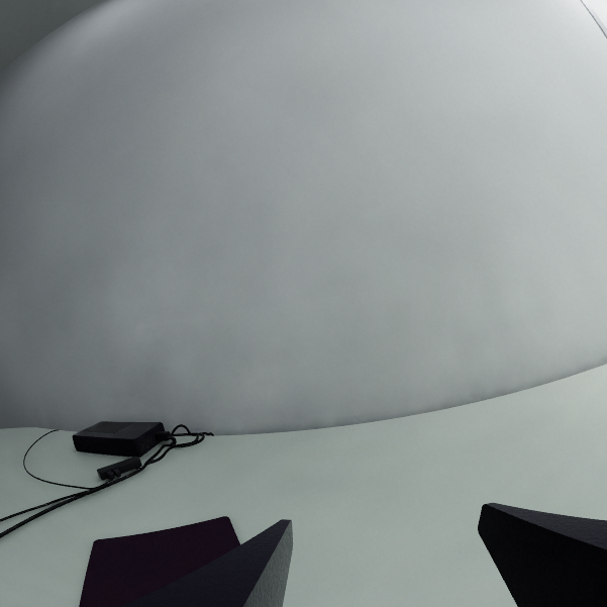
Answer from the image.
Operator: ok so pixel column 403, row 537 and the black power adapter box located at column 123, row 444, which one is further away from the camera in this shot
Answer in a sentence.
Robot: Comparing how far pixel column 403, row 537 and the black power adapter box located at column 123, row 444 are from the camera, the farther is the black power adapter box located at column 123, row 444.
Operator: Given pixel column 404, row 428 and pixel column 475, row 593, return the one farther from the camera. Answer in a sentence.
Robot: Between pixel column 404, row 428 and pixel column 475, row 593, the greater distance from the camera belongs to pixel column 404, row 428.
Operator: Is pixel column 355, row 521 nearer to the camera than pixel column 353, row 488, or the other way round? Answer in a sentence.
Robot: Between pixel column 353, row 488 and pixel column 355, row 521, the one more in the foreground is pixel column 355, row 521.
